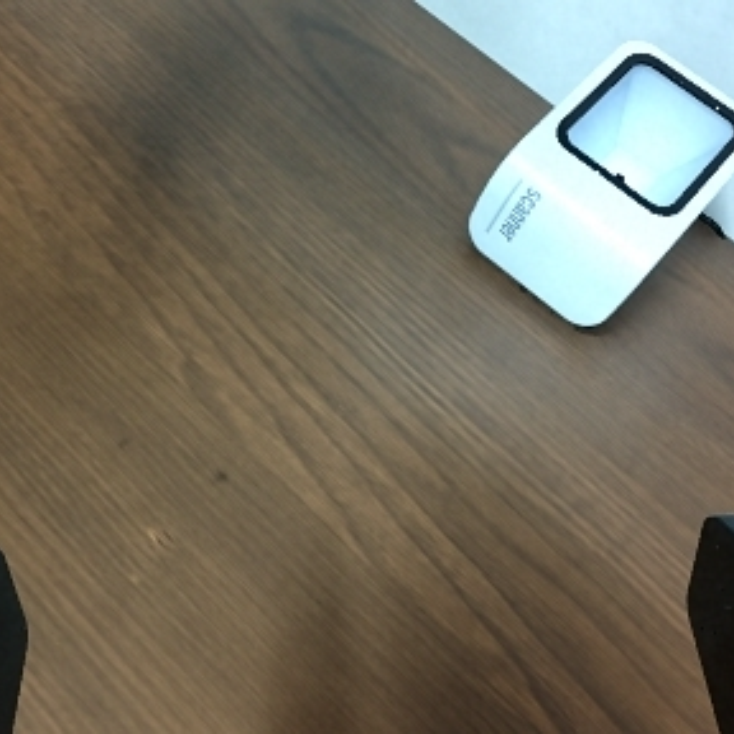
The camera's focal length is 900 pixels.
Width across the white barcode scanner at (592, 166), please. Answer: about 8.8 cm
What is the real-world size of the white barcode scanner at (592, 166) at its longest? Answer: about 14.4 cm
At what distance from the camera does the white barcode scanner at (592, 166) appear? Answer: about 44.2 cm
